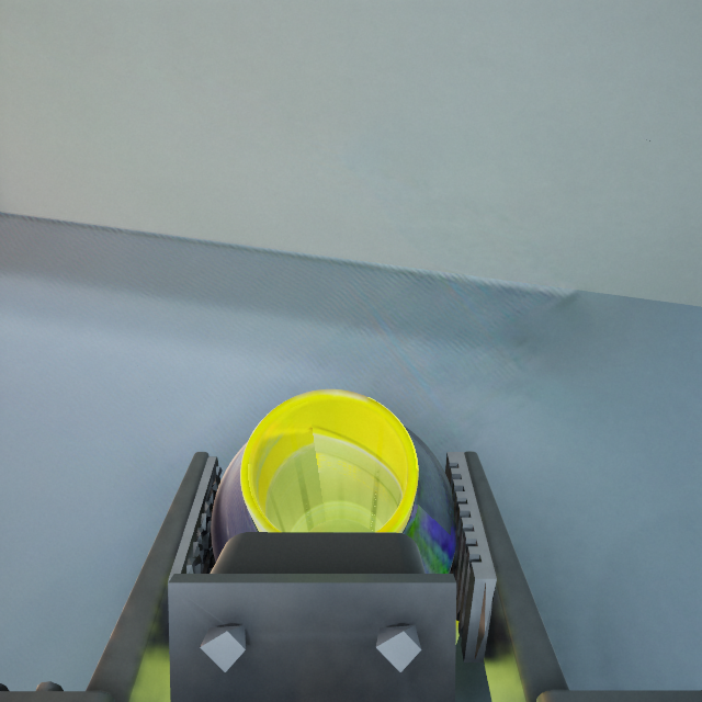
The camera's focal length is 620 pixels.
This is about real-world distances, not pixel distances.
Q: distance between pixel 237,559 and pixel 217,552?
About 70 millimeters.
What's the length of the vector from pixel 346,443 to pixel 457,453?
About 28 millimeters, straight-line.
depth of pixel 332,589
Somewhere near 58 millimeters.
In this picture, how far from the camera is pixel 237,559?
The camera is 67 millimeters from pixel 237,559.
